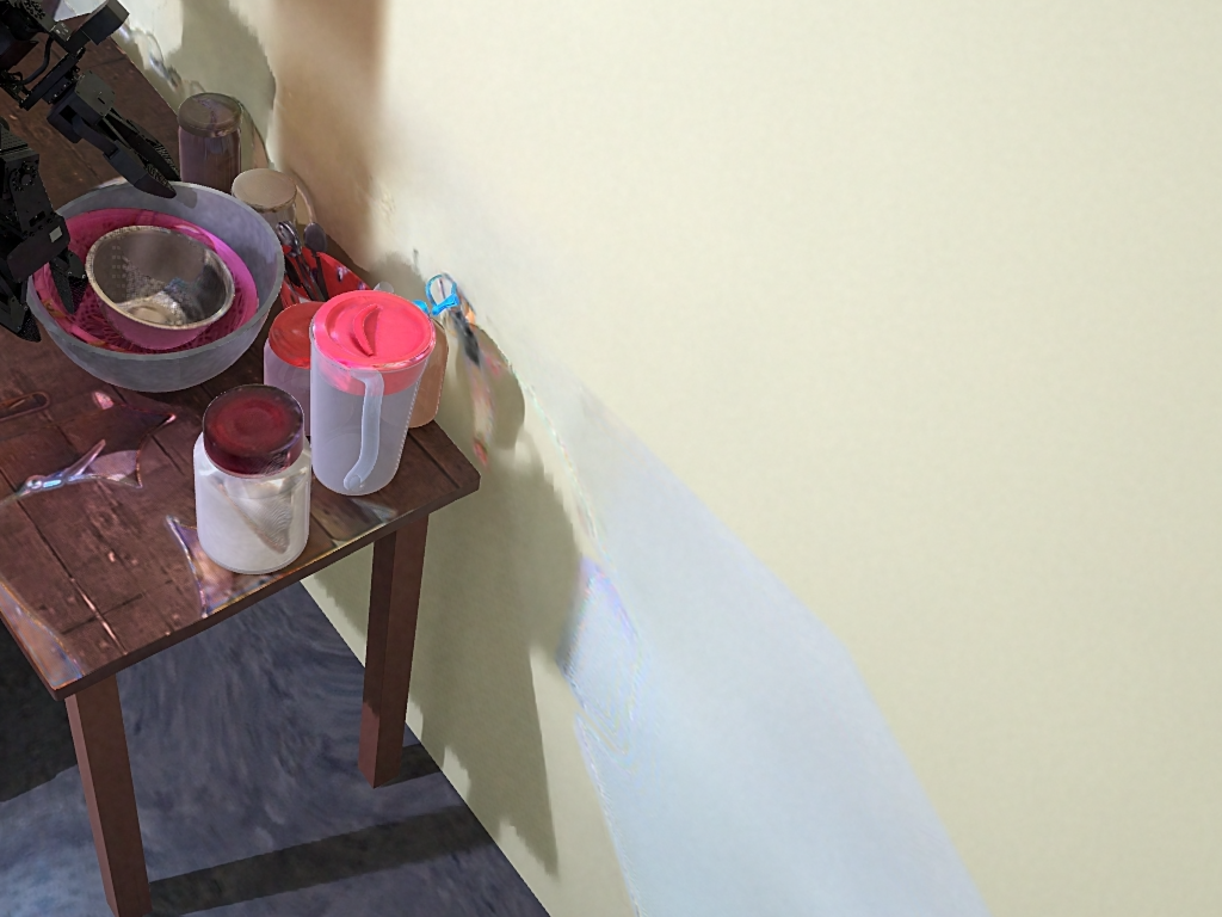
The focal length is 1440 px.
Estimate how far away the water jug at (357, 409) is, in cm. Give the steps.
Real span ≈ 11.9 cm
Edge pixels: (310, 396), (409, 425)
Span in the image = √((409 - 310)² + (425 - 396)²) = 103 px
Depth = focal length · real span / span in the image = 1440 · 11.9 / 103 = 166.4 cm
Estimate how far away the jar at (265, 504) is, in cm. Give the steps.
Real span ≈ 12.3 cm
Edge pixels: (195, 502), (310, 506)
Span in the image = √((310 - 195)² + (506 - 502)²) = 115 px
Depth = focal length · real span / span in the image = 1440 · 12.3 / 115 = 154.0 cm
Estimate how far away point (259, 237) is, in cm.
183.1
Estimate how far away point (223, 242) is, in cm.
186.7
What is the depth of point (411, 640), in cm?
208.2
